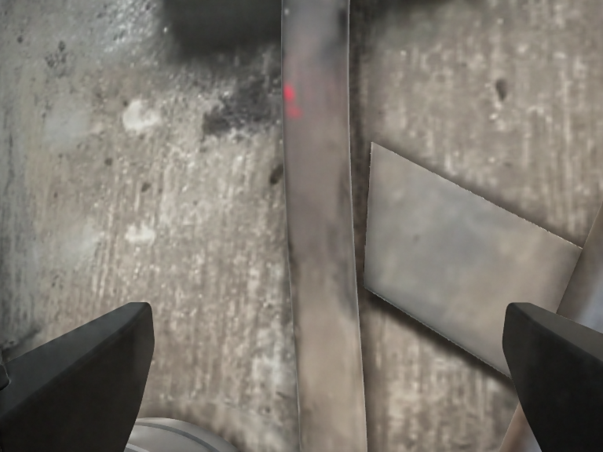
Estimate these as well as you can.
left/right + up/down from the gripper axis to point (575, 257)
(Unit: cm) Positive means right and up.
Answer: [12.4, -4.9]
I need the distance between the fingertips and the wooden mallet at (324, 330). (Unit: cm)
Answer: 18.4
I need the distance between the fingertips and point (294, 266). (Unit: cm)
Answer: 18.7
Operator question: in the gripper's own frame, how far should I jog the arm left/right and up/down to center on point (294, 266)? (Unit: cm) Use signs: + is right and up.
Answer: [-0.9, -6.2]
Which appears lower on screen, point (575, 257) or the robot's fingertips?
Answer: the robot's fingertips
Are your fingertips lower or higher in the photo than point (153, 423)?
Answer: higher
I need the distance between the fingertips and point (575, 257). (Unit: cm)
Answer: 20.5
